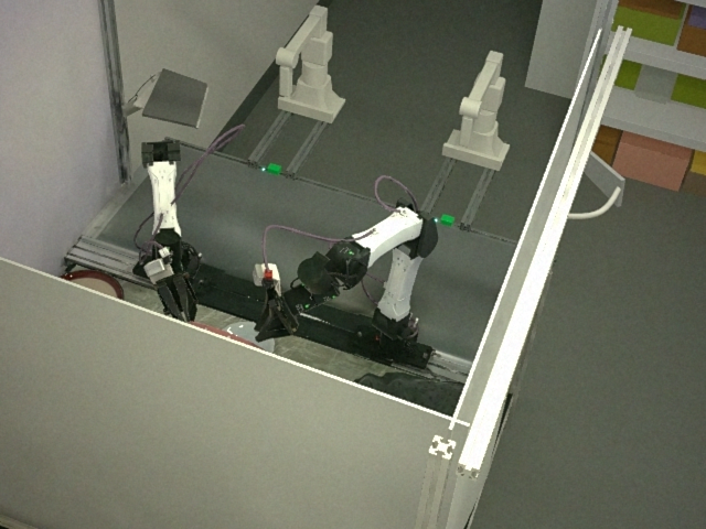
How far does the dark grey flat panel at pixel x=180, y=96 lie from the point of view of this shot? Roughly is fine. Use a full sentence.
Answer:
The distance from the camera to the dark grey flat panel at pixel x=180, y=96 comes out to 2.8 meters.
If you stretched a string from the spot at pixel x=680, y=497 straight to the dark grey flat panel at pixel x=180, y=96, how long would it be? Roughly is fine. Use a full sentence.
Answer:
From the spot at pixel x=680, y=497 to the dark grey flat panel at pixel x=180, y=96 it is 1.9 meters.
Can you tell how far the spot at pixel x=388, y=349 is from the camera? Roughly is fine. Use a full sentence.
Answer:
The z-distance from the camera to the spot at pixel x=388, y=349 is 2.7 meters.
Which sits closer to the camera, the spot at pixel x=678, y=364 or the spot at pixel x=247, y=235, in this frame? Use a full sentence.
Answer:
Depth-wise, of the spot at pixel x=678, y=364 and the spot at pixel x=247, y=235, the nearer is the spot at pixel x=247, y=235.
